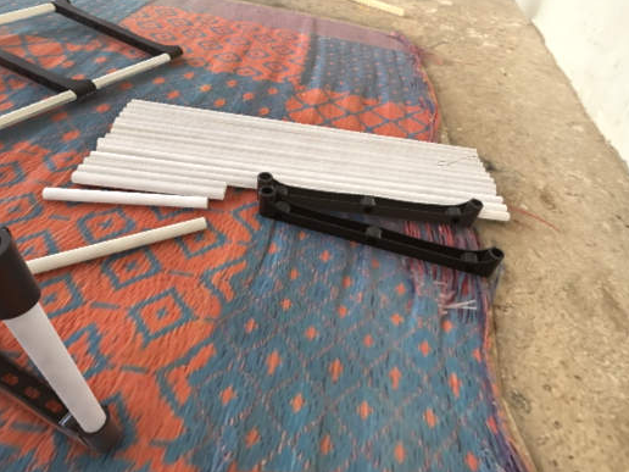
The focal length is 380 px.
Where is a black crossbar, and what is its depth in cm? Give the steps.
Position in the image: (400, 243)
Edge pixels: (258, 199), (498, 264)
Apparent span = √((498 - 258)² + (264 - 199)²) = 249 px
True span ≈ 29.2 cm
Depth = focal length · true span / apparent span = 380 · 29.2 / 249 = 44.6 cm
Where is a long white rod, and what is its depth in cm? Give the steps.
Position in the image: (435, 168)
Edge pixels: (112, 124), (489, 175)
Apparent span = √((489 - 112)² + (175 - 124)²) = 380 px
True span ≈ 57.5 cm
Depth = focal length · true span / apparent span = 380 · 57.5 / 380 = 57.5 cm
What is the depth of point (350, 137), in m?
0.630
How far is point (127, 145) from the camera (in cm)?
51.9
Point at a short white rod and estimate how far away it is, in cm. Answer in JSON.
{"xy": [89, 196], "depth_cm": 43.9}
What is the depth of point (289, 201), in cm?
47.7
